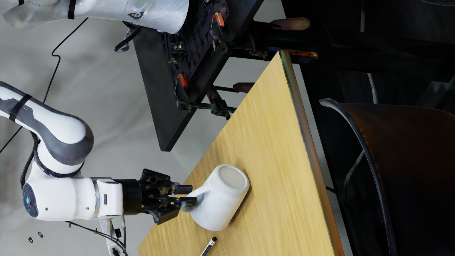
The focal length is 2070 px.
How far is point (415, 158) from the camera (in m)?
3.97
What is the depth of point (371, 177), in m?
5.42
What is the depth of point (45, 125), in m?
4.13
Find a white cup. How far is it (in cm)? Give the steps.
Position in the image: (223, 190)
Endpoints: (197, 223), (235, 166)
Span in pixels = √((235 − 197)² + (223 − 166)²) = 69 px
Physical span ≈ 14.3 cm
Depth = focal length × physical span / span in pixels = 2070 × 14.3 / 69 = 429.0 cm
